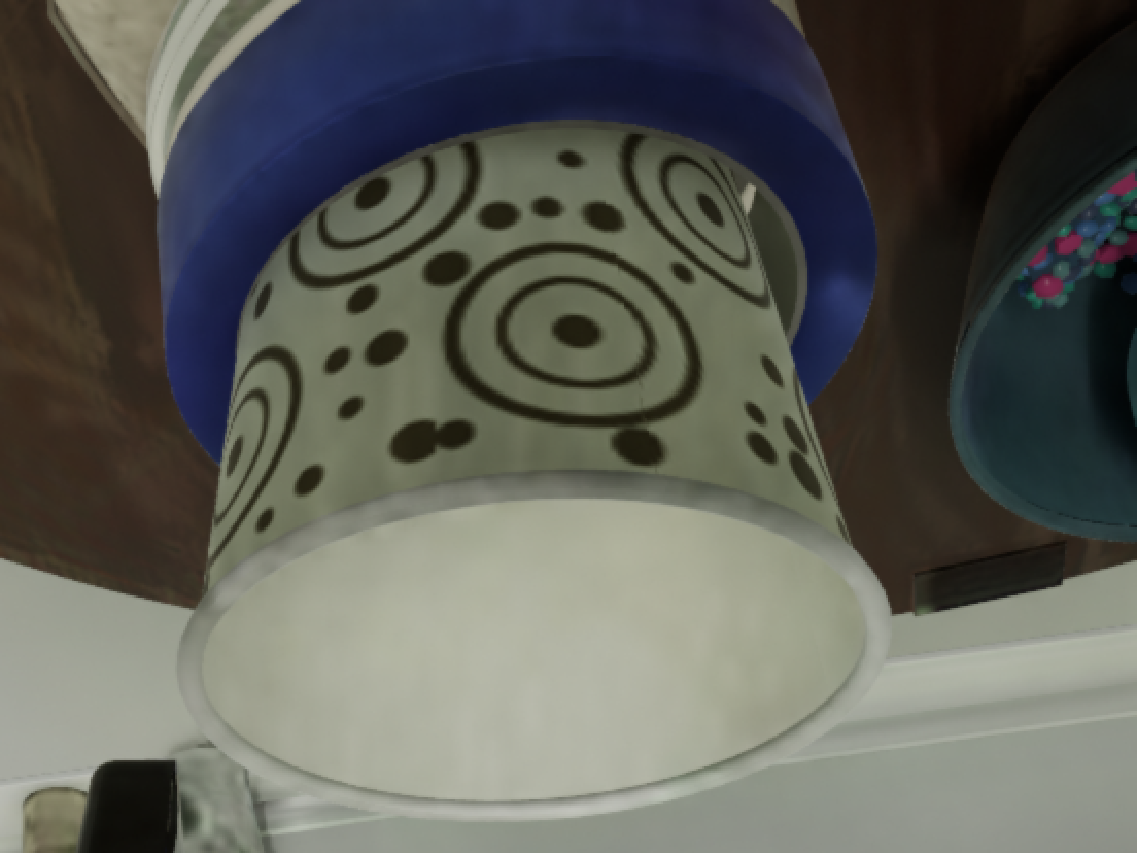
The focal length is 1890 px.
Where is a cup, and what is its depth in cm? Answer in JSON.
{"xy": [555, 540], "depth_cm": 28.5}
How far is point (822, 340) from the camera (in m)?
0.27
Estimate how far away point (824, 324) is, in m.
0.27
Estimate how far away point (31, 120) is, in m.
0.44
